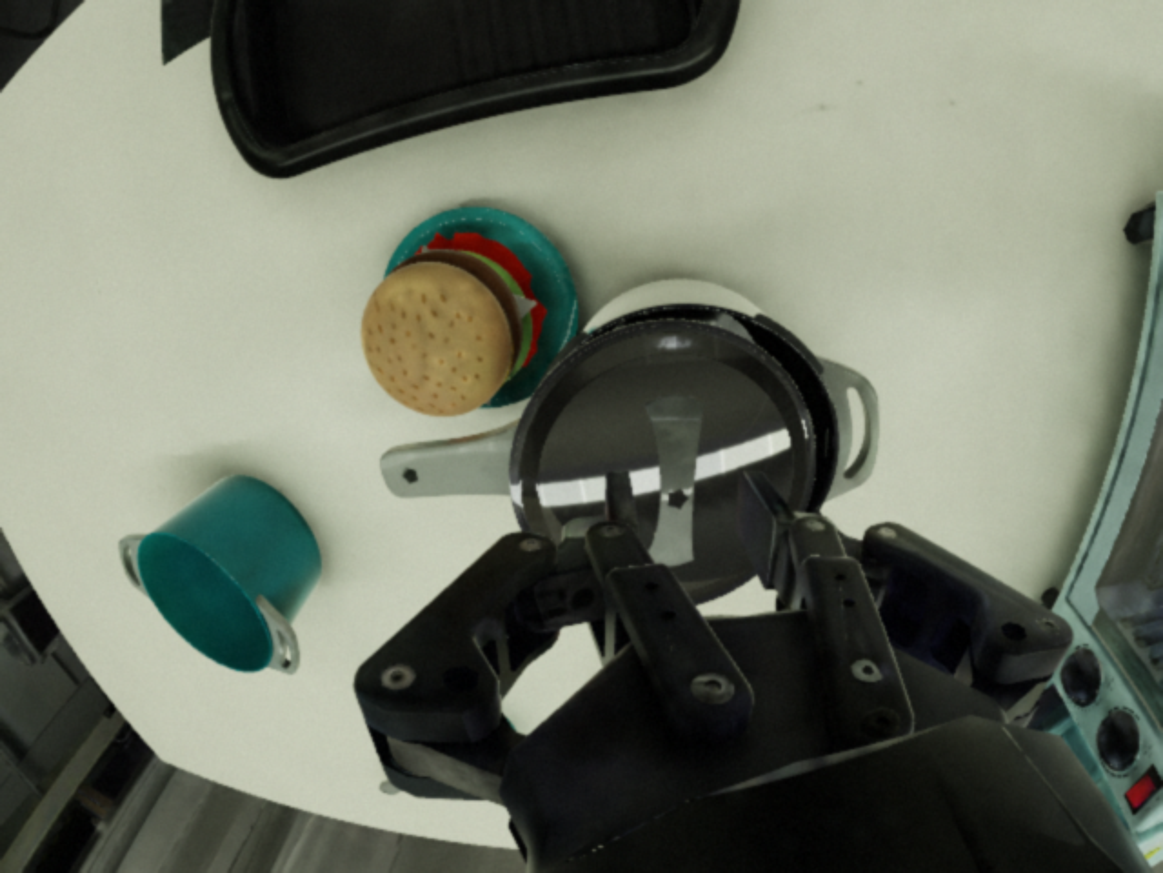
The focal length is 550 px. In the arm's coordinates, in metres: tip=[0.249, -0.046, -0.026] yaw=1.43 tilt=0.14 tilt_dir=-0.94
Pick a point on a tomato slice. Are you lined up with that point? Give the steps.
Tomato slice: at (509, 259)
Going straight down, the gripper lands at: (681, 488)
Gap right in the picture ≈ -0.071 m
Gap up in the picture ≈ 0.065 m
Picture right, in the arm's axes = (cos(yaw), sin(yaw)) = (cos(1.43), sin(1.43)) = (0.140, 0.990)
Picture up, in the arm's axes = (-sin(yaw), cos(yaw)) = (-0.990, 0.140)
Move = gap right × picture right + gap up × picture up = -0.071 × (0.140, 0.990) + 0.065 × (-0.990, 0.140) = (-0.074, -0.061) m
Target = tip + move = (0.249, -0.046) + (-0.074, -0.061) = (0.175, -0.107) m
Distance to move = √((-0.074)² + (-0.061)²) = 0.096 m
Lined up (within 0.02 m)? 0.096 ≥ 0.02, so no
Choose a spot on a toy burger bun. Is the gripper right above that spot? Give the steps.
Toy burger bun: at (451, 368)
Going straight down, the gripper lands at: (681, 488)
Gap right in the picture ≈ -0.085 m
Gap up in the picture ≈ 0.029 m
Picture right, in the arm's axes = (cos(yaw), sin(yaw)) = (cos(1.43), sin(1.43)) = (0.140, 0.990)
Picture up, in the arm's axes = (-sin(yaw), cos(yaw)) = (-0.990, 0.140)
Move = gap right × picture right + gap up × picture up = -0.085 × (0.140, 0.990) + 0.029 × (-0.990, 0.140) = (-0.041, -0.080) m
Target = tip + move = (0.249, -0.046) + (-0.041, -0.080) = (0.208, -0.126) m
Distance to move = √((-0.041)² + (-0.080)²) = 0.090 m
Lined up (within 0.02 m)? 0.090 ≥ 0.02, so no
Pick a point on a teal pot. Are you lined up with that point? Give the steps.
Teal pot: at (218, 599)
Going straight down, the gripper lands at: (681, 488)
Gap right in the picture ≈ -0.316 m
Gap up in the picture ≈ -0.159 m
Picture right, in the arm's axes = (cos(yaw), sin(yaw)) = (cos(1.43), sin(1.43)) = (0.140, 0.990)
Picture up, in the arm's axes = (-sin(yaw), cos(yaw)) = (-0.990, 0.140)
Move = gap right × picture right + gap up × picture up = -0.316 × (0.140, 0.990) + (-0.159) × (-0.990, 0.140) = (0.113, -0.335) m
Target = tip + move = (0.249, -0.046) + (0.113, -0.335) = (0.362, -0.381) m
Distance to move = √(0.113² + (-0.335)²) = 0.354 m
Lined up (within 0.02 m)? 0.354 ≥ 0.02, so no
